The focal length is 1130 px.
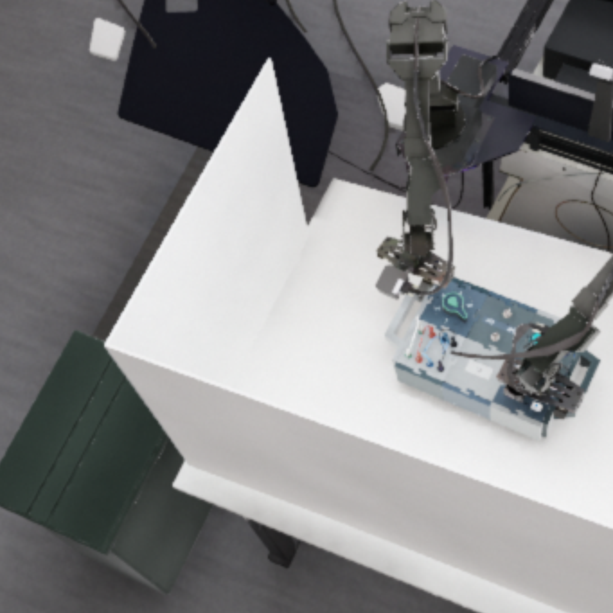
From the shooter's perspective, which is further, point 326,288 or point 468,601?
point 326,288

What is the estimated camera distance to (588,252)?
232.8cm

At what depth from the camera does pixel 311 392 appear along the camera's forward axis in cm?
228.6

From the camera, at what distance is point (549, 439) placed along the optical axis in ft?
7.109

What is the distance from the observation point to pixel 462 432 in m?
2.200

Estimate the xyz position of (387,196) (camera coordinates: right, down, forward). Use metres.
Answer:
(0.174, -0.235, 2.461)

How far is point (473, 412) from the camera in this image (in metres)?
2.199

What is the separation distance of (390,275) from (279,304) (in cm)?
38.4

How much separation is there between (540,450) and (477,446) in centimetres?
11.8

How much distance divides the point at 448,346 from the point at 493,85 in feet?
1.945

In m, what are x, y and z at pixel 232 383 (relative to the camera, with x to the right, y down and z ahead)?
(-0.151, 0.159, 2.323)

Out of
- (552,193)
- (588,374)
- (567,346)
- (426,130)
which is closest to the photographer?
(567,346)

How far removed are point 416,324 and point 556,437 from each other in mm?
345

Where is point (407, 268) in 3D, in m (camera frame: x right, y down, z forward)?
(0.184, -0.068, 2.078)

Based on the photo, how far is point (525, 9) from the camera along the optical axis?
8.145 ft

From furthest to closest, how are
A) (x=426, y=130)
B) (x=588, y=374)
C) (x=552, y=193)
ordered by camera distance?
1. (x=552, y=193)
2. (x=588, y=374)
3. (x=426, y=130)

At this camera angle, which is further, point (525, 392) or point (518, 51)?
point (518, 51)

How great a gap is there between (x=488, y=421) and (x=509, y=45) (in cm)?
81.6

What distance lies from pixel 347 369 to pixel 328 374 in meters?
0.042

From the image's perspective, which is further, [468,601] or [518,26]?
[518,26]

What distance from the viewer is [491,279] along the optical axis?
2.335m

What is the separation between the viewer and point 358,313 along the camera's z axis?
2348 millimetres

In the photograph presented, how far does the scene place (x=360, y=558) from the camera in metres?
2.121
